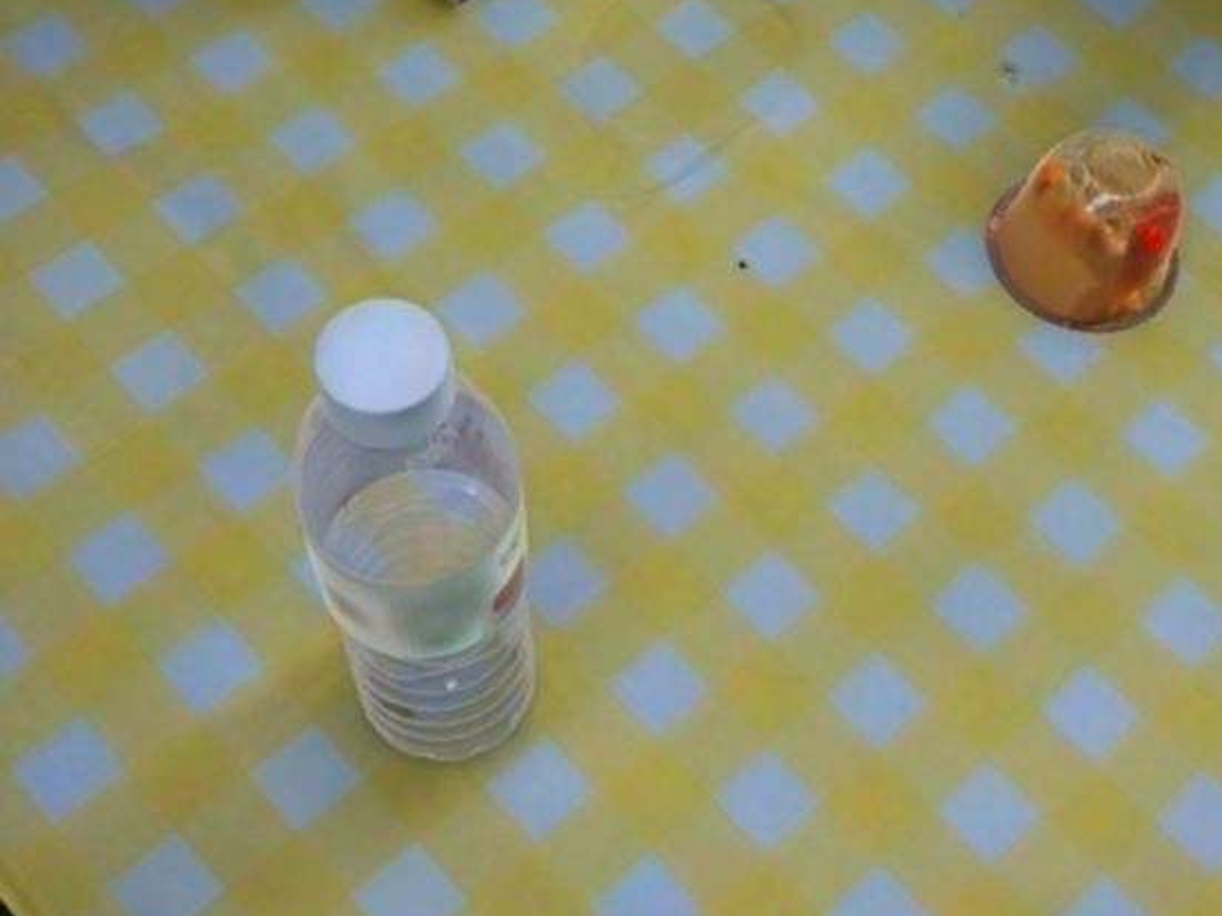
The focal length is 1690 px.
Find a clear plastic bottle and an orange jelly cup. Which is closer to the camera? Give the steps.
Clear plastic bottle: at (453, 686), depth ≈ 51.8 cm
Orange jelly cup: at (1101, 229), depth ≈ 66.0 cm
Depths: 51.8 < 66.0
Closer: clear plastic bottle
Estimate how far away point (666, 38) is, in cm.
74.8
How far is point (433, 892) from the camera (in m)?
0.56
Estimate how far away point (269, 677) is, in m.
0.59
